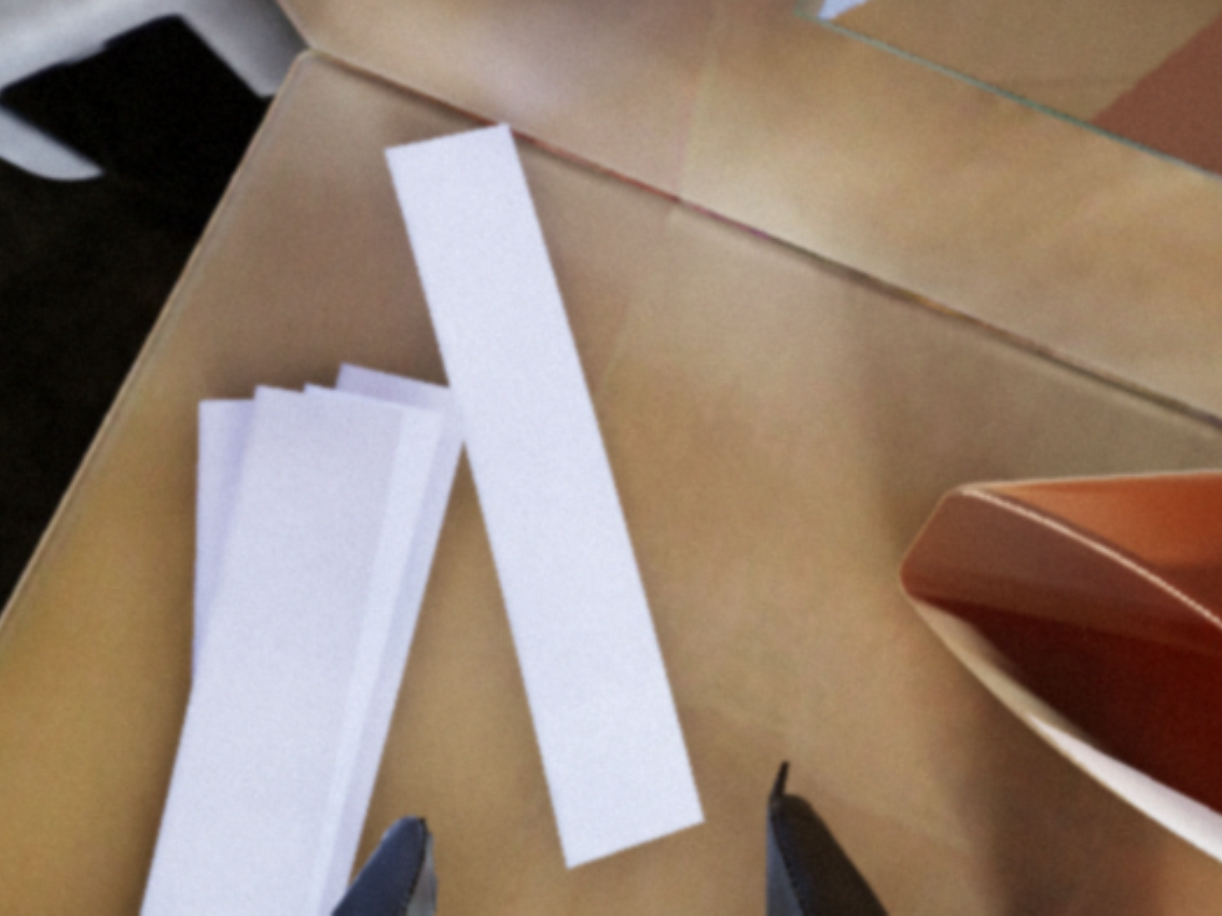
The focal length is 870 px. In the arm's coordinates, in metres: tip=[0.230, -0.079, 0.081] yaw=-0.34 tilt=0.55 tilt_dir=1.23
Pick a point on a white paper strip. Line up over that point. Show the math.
White paper strip: pixel (568, 669)
Spot straight below the gripper: (603, 789)
Gap right in the image ≈ -0.004 m
Gap up in the image ≈ 0.015 m
Image right, in the arm's axes = (cos(yaw), sin(yaw)) = (cos(-0.34), sin(-0.34)) = (0.943, -0.333)
Image up, in the arm's axes = (-sin(yaw), cos(yaw)) = (0.333, 0.943)
Move = gap right · image right + gap up · image up = -0.004 · (0.943, -0.333) + 0.015 · (0.333, 0.943) = (0.001, 0.015) m
Target = tip + move = (0.230, -0.079) + (0.001, 0.015) = (0.231, -0.064) m
Length of the move = √(0.001² + 0.015²) = 0.015 m
Lined up already (within 0.02 m)? 0.015 < 0.02, so yes
